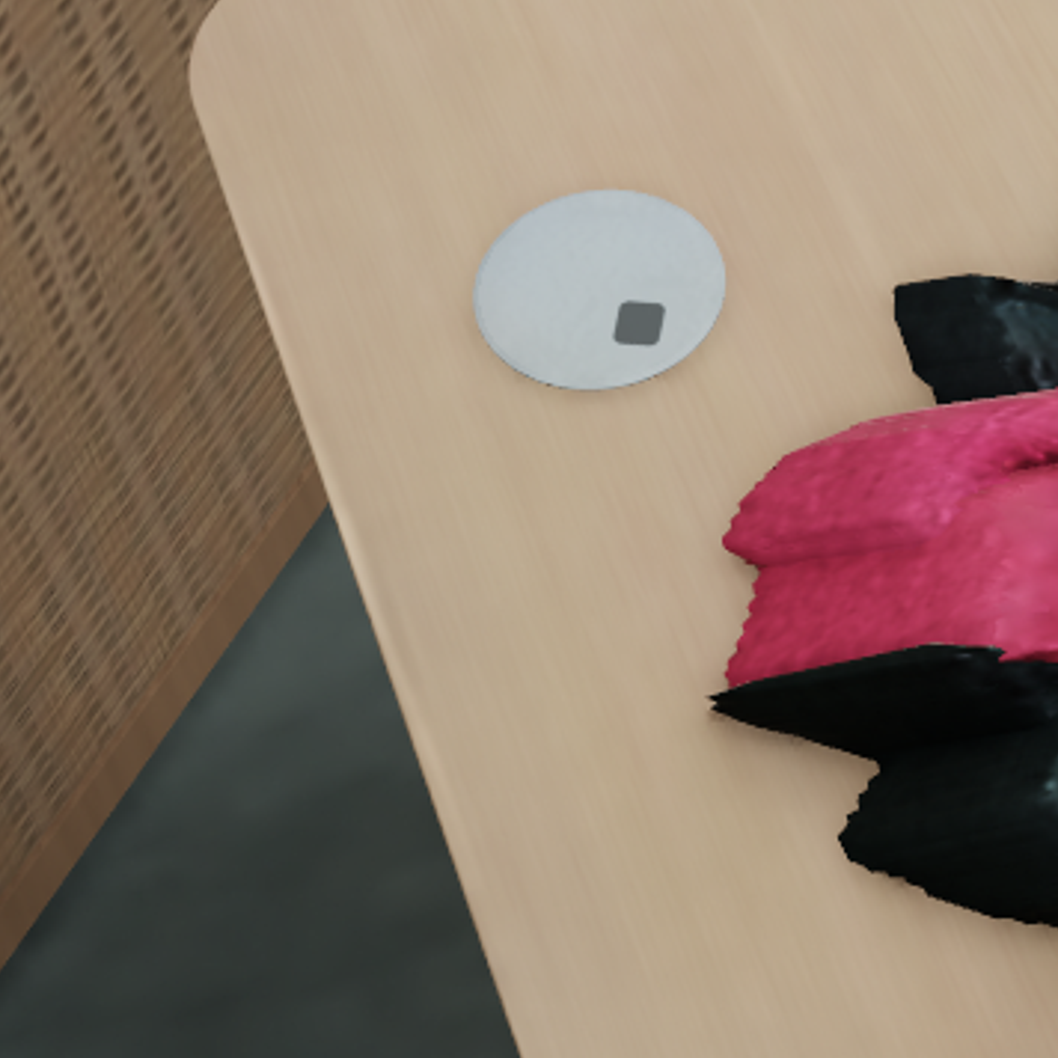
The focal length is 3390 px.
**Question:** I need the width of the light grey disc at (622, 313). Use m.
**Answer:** 0.078 metres.

